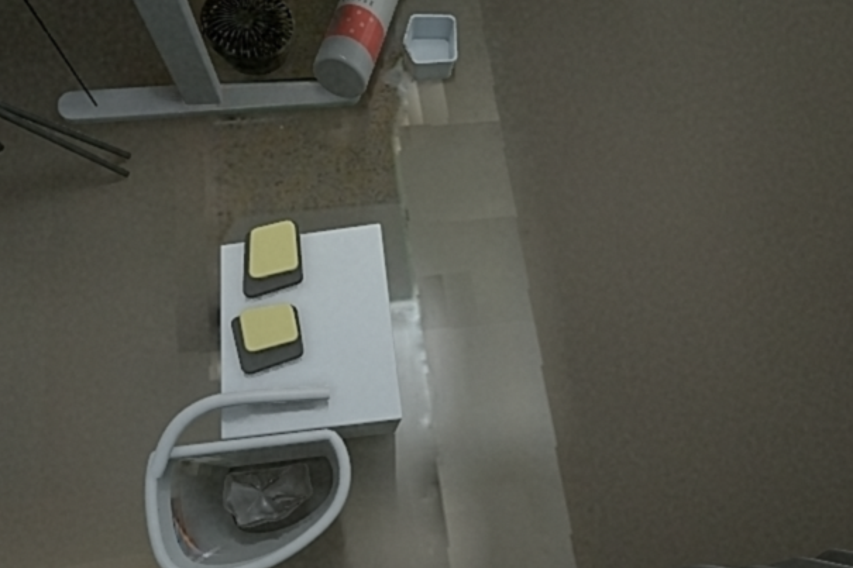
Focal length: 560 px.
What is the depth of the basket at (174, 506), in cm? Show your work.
Physical span ≈ 28.9 cm
Opposite edges: (145, 500), (350, 466)
Span in the image = √((350 - 145)² + (500 - 466)²) = 208 px
Distance from the camera = focal length · physical span / span in the image = 560 · 28.9 / 208 = 77.8 cm
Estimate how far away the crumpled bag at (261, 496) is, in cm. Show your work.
Physical span ≈ 15.4 cm
Opposite edges: (222, 502), (312, 489)
Span in the image = √((312 - 222)² + (502 - 489)²) = 91 px
Distance from the camera = focal length · physical span / span in the image = 560 · 15.4 / 91 = 94.8 cm
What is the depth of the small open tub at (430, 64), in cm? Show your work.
Physical span ≈ 15.0 cm
Opposite edges: (430, 14), (430, 79)
Span in the image = 79 - 14 = 65 px
Distance from the camera = focal length · physical span / span in the image = 560 · 15.0 / 65 = 129.2 cm
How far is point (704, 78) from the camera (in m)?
1.48
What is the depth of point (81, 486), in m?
1.08
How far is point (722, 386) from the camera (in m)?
1.27
